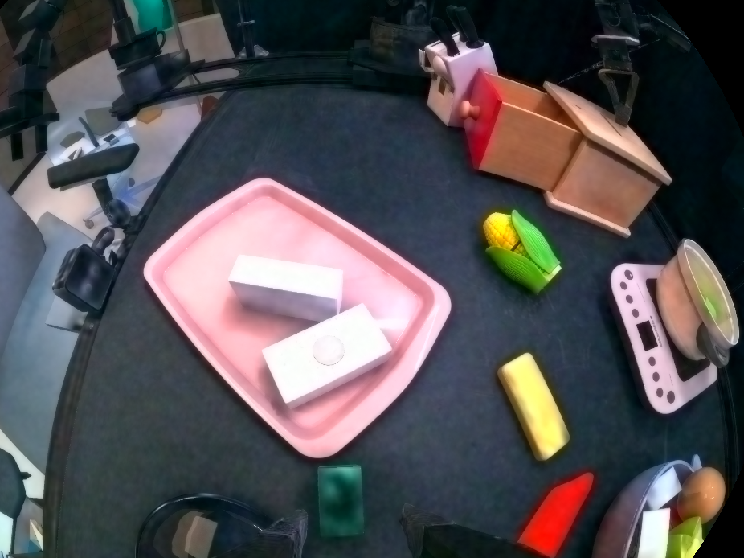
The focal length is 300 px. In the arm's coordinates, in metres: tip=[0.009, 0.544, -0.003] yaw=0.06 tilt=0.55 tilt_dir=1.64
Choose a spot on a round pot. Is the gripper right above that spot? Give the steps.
Round pot: at (669, 287)
Spot straight below the gripper: (351, 510)
Gap right in the picture ≈ 0.303 m
Gap up in the picture ≈ 0.113 m
Picture right, in the arm's axes = (cos(yaw), sin(yaw)) = (cos(0.06), sin(0.06)) = (0.998, 0.060)
Picture up, in the arm's axes = (-sin(yaw), cos(yaw)) = (-0.060, 0.998)
Move = gap right * picture right + gap up * picture up = 0.303 * (0.998, 0.060) + 0.113 * (-0.060, 0.998) = (0.296, 0.131) m
Target = tip + move = (0.009, 0.544) + (0.296, 0.131) = (0.305, 0.675) m
Length of the move = sqrt(0.296^2 + 0.131^2) = 0.324 m
Lined up (within 0.02 m)? 0.324 >= 0.02, so no
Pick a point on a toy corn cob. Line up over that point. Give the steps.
Toy corn cob: at (533, 240)
Spot straight below the gripper: (351, 510)
Gap right in the picture ≈ 0.145 m
Gap up in the picture ≈ 0.163 m
Picture right, in the arm's axes = (cos(yaw), sin(yaw)) = (cos(0.06), sin(0.06)) = (0.998, 0.060)
Picture up, in the arm's axes = (-sin(yaw), cos(yaw)) = (-0.060, 0.998)
Move = gap right * picture right + gap up * picture up = 0.145 * (0.998, 0.060) + 0.163 * (-0.060, 0.998) = (0.135, 0.171) m
Target = tip + move = (0.009, 0.544) + (0.135, 0.171) = (0.144, 0.715) m
Length of the move = sqrt(0.135^2 + 0.171^2) = 0.218 m
Lined up before moving (within 0.02 m)? 0.218 >= 0.02, so no
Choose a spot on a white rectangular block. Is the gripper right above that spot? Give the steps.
White rectangular block: at (309, 288)
Spot straight below the gripper: (351, 510)
Gap right in the picture ≈ -0.022 m
Gap up in the picture ≈ 0.124 m
Picture right, in the arm's axes = (cos(yaw), sin(yaw)) = (cos(0.06), sin(0.06)) = (0.998, 0.060)
Picture up, in the arm's axes = (-sin(yaw), cos(yaw)) = (-0.060, 0.998)
Move = gap right * picture right + gap up * picture up = -0.022 * (0.998, 0.060) + 0.124 * (-0.060, 0.998) = (-0.029, 0.122) m
Target = tip + move = (0.009, 0.544) + (-0.029, 0.122) = (-0.020, 0.666) m
Length of the move = sqrt((-0.029)^2 + 0.122^2) = 0.125 m
Lined up (within 0.02 m)? 0.125 >= 0.02, so no
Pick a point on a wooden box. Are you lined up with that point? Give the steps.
Wooden box: at (580, 174)
Spot straight below the gripper: (351, 510)
Gap right in the picture ≈ 0.263 m
Gap up in the picture ≈ 0.261 m
Picture right, in the arm's axes = (cos(yaw), sin(yaw)) = (cos(0.06), sin(0.06)) = (0.998, 0.060)
Picture up, in the arm's axes = (-sin(yaw), cos(yaw)) = (-0.060, 0.998)
Move = gap right * picture right + gap up * picture up = 0.263 * (0.998, 0.060) + 0.261 * (-0.060, 0.998) = (0.247, 0.276) m
Target = tip + move = (0.009, 0.544) + (0.247, 0.276) = (0.256, 0.820) m
Length of the move = sqrt(0.247^2 + 0.276^2) = 0.370 m
Lined up (within 0.02 m)? 0.370 >= 0.02, so no
